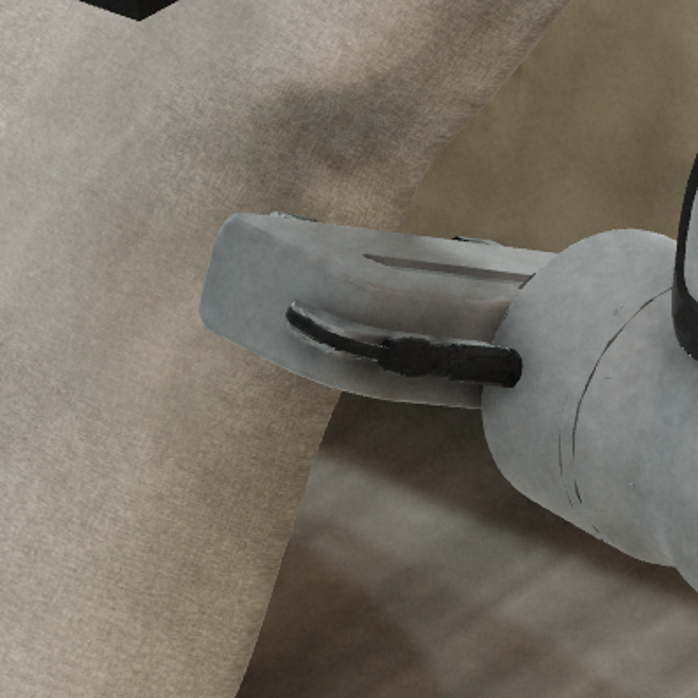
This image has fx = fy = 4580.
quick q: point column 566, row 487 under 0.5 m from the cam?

no

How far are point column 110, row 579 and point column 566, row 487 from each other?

A straight line from point column 110, row 579 to point column 566, row 487 would be 0.20 m long.

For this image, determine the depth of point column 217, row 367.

Point column 217, row 367 appears at a camera distance of 1.46 m.

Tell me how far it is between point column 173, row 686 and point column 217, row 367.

The actual distance between point column 173, row 686 and point column 217, row 367 is close to 0.11 m.

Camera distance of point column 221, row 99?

The distance from the camera to point column 221, row 99 comes out to 1.44 m.

